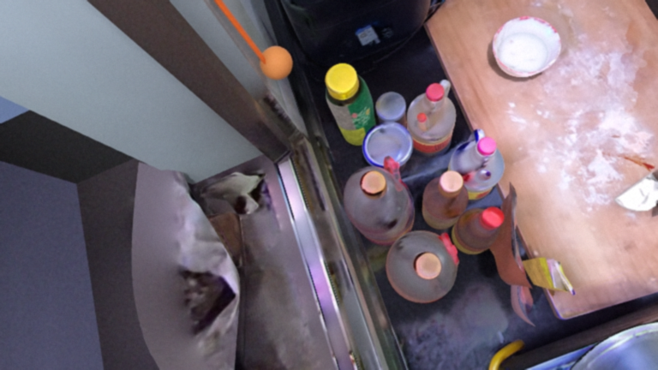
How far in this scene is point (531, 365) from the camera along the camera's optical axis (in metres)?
0.639

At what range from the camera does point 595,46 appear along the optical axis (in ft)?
2.629

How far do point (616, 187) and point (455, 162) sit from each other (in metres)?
0.308

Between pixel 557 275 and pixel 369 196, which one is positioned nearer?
pixel 369 196

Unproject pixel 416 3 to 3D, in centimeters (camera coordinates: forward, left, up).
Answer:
(78.9, -16.8, 34.6)

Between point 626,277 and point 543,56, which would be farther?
point 543,56

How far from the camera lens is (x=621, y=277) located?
0.701 metres

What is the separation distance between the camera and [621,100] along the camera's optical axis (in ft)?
2.521

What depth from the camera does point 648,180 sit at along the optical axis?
2.279 ft

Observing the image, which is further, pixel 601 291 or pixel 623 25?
pixel 623 25

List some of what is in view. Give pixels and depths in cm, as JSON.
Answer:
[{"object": "clear bottle", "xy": [440, 115], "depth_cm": 68.3}, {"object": "orange sphere", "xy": [281, 60], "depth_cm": 56.8}, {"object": "white bowl", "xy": [522, 49], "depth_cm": 79.6}]

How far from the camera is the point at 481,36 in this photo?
0.853m

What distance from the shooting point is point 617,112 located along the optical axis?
0.765 m

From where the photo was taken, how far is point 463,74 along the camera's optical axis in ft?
2.761

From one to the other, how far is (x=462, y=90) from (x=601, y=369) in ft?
1.760

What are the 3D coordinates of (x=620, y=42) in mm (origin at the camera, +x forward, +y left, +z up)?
(794, -560, 274)

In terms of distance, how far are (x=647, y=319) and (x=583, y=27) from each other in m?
0.546

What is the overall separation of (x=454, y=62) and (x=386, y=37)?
0.148 meters
